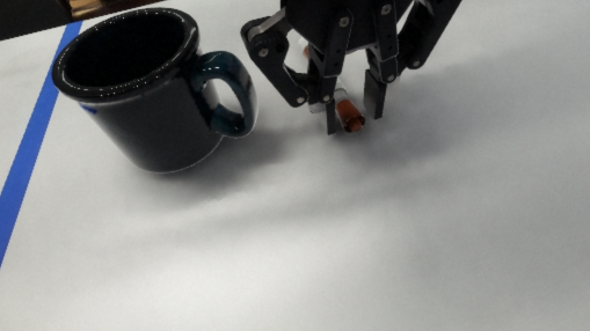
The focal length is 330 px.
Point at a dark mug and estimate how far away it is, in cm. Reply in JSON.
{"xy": [143, 112], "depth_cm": 21.6}
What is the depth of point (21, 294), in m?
0.23
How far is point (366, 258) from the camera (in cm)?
21.0
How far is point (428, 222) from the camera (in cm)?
21.8
